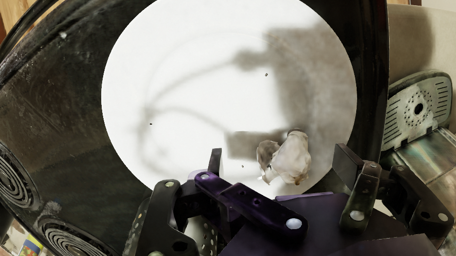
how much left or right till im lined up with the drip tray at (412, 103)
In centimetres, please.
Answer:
right 20.0
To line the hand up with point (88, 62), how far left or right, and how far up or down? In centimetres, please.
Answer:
left 17.5, then up 8.1
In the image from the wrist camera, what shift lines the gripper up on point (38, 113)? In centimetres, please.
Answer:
left 27.9, then up 3.6
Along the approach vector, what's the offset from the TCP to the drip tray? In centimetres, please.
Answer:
6.3
